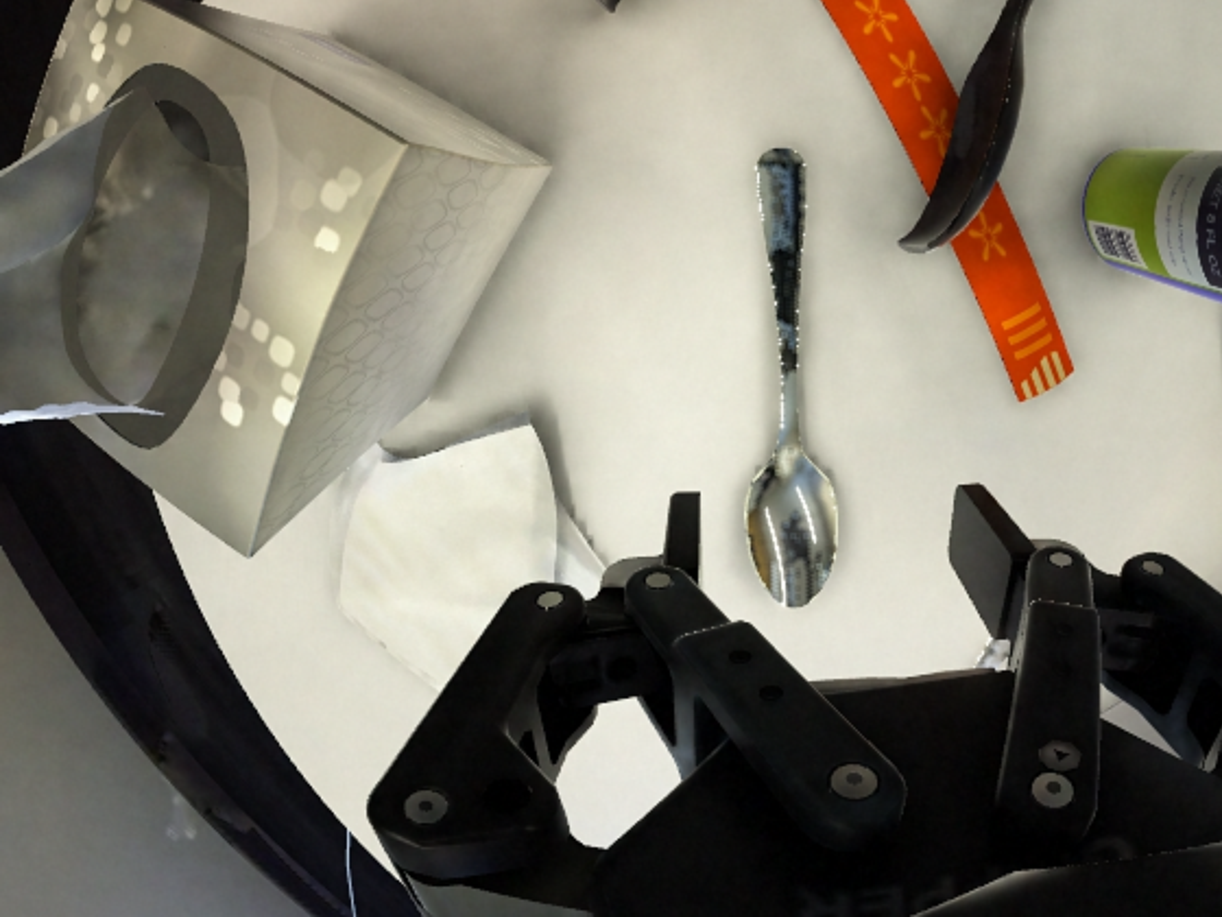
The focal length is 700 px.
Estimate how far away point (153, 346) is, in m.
0.153
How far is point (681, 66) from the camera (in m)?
0.232
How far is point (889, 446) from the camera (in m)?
0.275
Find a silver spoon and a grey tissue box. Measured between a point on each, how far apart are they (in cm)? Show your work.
Silver spoon: pixel (797, 538), depth ≈ 28.0 cm
Grey tissue box: pixel (153, 208), depth ≈ 14.0 cm
Gap in the image plane ≈ 21.2 cm
Depth gap = 28.0 - 14.0 = 14.0 cm
Total distance = sqrt(gap in the image plane^2 + depth gap^2) = sqrt(21.2^2 + 14.0^2) = 25.4 cm
